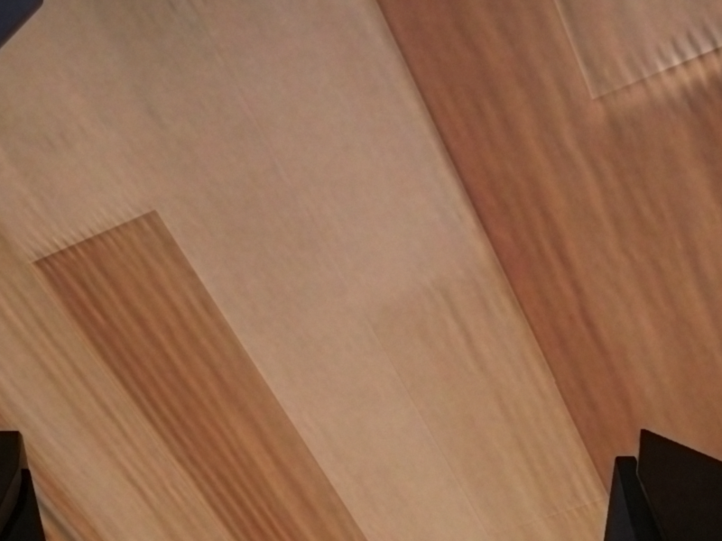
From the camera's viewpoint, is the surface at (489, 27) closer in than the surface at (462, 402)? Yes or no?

yes

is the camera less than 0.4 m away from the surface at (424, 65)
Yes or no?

yes

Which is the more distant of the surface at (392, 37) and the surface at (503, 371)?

surface at (503, 371)

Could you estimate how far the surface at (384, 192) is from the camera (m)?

0.219

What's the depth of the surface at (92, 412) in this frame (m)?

0.251

